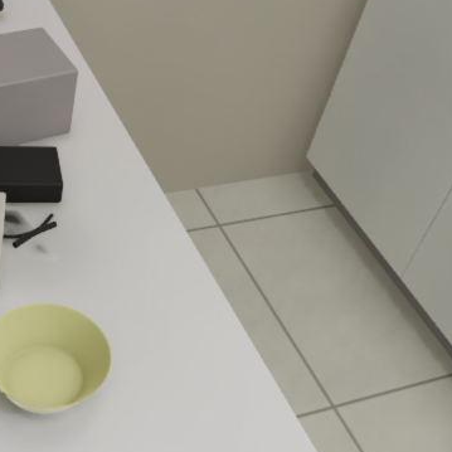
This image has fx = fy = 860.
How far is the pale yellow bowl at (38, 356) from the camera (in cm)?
95.3
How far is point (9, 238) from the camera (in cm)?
108.8
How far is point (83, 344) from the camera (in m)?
0.960
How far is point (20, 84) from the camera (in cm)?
114.1
